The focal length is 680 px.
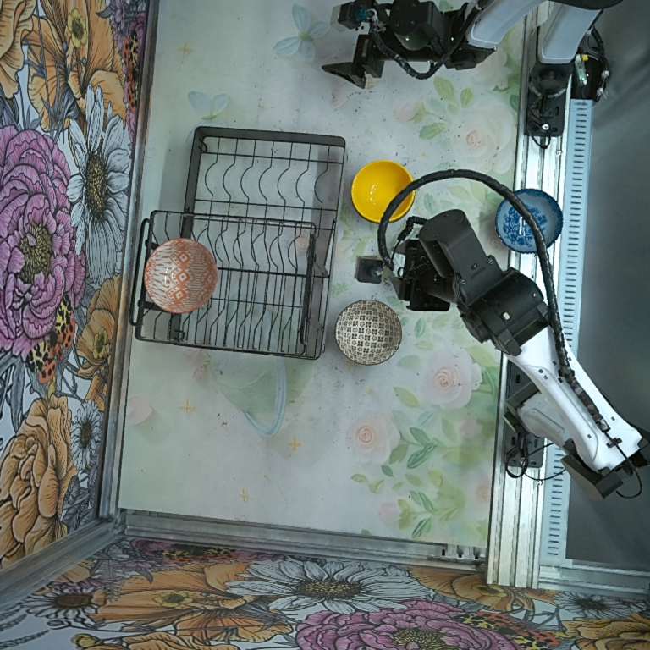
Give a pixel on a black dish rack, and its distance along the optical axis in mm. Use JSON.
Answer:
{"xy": [327, 140], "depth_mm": 1241}

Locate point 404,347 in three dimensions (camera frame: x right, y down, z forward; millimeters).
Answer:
(148, 41, 1254)

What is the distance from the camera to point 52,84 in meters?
1.031

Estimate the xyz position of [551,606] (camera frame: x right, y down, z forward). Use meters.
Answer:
(0.376, 0.467, 1.125)

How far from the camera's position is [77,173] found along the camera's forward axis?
3.697 ft

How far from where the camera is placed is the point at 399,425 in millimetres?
1246

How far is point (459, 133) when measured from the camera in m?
1.268

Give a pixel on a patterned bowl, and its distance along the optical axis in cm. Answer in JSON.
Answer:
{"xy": [178, 264], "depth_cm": 108.6}

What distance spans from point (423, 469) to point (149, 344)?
56.7 centimetres

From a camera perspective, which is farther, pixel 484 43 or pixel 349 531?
pixel 349 531

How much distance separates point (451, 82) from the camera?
1.275 m

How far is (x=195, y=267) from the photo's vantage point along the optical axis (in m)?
1.085

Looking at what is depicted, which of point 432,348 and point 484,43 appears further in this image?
point 432,348

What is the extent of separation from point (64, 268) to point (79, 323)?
4.41 inches

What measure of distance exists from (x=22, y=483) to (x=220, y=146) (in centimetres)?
69.8

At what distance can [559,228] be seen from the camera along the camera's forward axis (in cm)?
119.0

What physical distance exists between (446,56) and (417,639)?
2.869 feet

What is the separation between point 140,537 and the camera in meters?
1.342
